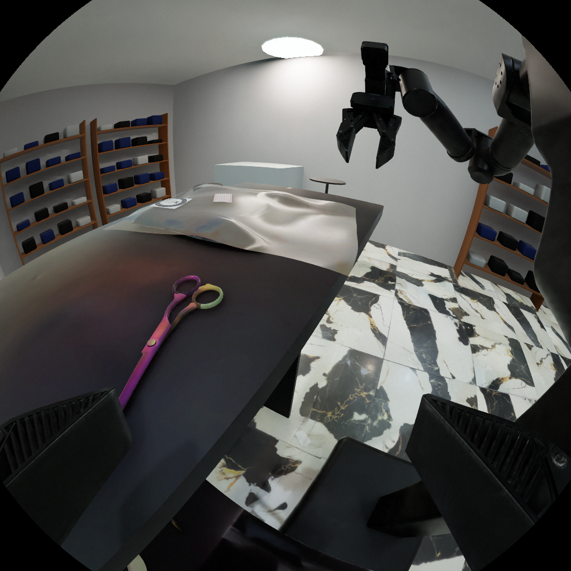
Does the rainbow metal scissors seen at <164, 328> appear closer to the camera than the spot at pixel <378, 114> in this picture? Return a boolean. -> true
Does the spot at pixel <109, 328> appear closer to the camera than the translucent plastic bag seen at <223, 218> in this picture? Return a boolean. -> true
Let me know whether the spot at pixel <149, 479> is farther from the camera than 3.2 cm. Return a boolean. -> true
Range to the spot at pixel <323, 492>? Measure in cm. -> 66.6 cm
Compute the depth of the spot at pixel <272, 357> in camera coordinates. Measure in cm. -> 13.6 cm
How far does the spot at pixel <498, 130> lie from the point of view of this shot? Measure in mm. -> 270 mm
